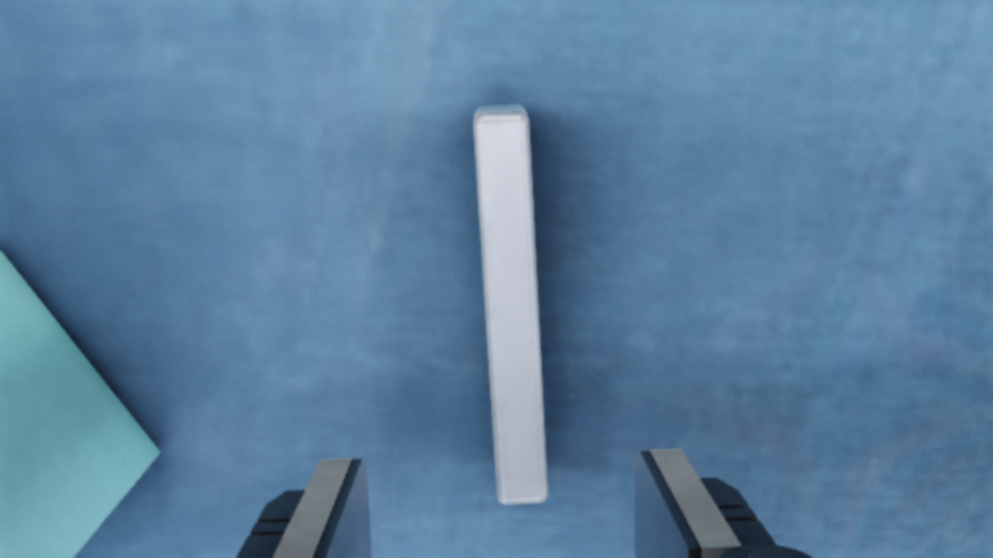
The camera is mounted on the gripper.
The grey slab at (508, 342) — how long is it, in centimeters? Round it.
9
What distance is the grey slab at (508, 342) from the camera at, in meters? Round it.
0.22
